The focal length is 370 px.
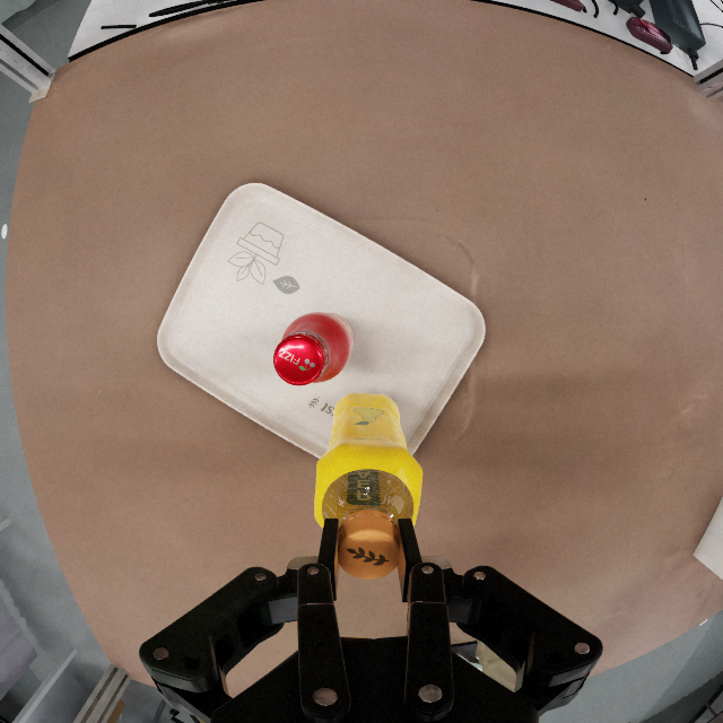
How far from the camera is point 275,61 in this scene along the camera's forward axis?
329 mm

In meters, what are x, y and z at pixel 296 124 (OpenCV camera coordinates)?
(-0.071, -0.260, 0.342)

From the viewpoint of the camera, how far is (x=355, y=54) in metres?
0.329

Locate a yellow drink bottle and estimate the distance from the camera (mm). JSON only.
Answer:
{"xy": [390, 487], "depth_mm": 182}

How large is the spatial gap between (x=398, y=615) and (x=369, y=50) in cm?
72.9

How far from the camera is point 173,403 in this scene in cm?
38.3

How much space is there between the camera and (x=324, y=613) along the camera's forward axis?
0.299 ft

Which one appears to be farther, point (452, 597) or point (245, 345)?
point (245, 345)

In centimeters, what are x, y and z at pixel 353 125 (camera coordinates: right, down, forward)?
(-0.9, -25.6, 34.3)

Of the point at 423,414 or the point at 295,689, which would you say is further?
the point at 423,414

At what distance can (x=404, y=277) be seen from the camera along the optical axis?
0.362 metres

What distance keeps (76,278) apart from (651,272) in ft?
2.422

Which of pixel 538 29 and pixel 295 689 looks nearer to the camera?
pixel 295 689

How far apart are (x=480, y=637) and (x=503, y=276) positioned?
0.342 m

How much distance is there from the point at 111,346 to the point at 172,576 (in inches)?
13.09

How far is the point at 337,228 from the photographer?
350 mm

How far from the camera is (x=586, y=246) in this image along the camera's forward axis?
14.15 inches

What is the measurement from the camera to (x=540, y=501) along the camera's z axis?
15.76 inches
